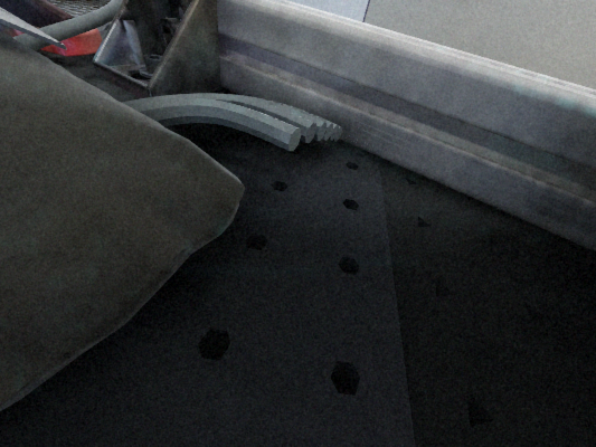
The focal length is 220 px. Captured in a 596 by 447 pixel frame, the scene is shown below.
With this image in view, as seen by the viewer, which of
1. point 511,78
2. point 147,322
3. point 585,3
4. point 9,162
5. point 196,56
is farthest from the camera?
point 585,3

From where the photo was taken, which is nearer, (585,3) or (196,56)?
(196,56)

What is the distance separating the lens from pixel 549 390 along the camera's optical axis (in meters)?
0.047

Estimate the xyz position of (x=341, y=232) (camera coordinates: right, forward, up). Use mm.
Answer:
(13, 67, -3)

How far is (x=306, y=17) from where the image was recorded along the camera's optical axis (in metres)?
0.085

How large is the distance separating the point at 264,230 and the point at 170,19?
0.370 ft

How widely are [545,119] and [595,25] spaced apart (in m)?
1.012

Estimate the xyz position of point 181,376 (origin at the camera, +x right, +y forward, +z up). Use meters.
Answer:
(-0.020, 0.038, -0.026)

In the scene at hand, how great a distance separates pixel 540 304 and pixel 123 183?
99 mm

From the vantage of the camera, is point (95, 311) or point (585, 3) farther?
point (585, 3)

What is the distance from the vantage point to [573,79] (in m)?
0.670

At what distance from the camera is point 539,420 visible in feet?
0.140

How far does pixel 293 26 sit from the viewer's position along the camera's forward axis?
8.8 centimetres

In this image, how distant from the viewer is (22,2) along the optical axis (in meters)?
0.112

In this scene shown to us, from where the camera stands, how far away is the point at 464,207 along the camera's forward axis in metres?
0.088

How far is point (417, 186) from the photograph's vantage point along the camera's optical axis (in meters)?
0.093

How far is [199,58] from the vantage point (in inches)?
4.08

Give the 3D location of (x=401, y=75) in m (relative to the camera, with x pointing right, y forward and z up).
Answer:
(0.037, 0.079, 0.052)

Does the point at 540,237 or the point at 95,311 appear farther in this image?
the point at 540,237

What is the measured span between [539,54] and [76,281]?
1.077 m

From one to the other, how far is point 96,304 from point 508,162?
0.124 m

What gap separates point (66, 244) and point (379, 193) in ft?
0.273

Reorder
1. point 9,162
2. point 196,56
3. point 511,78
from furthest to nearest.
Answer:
1. point 196,56
2. point 511,78
3. point 9,162
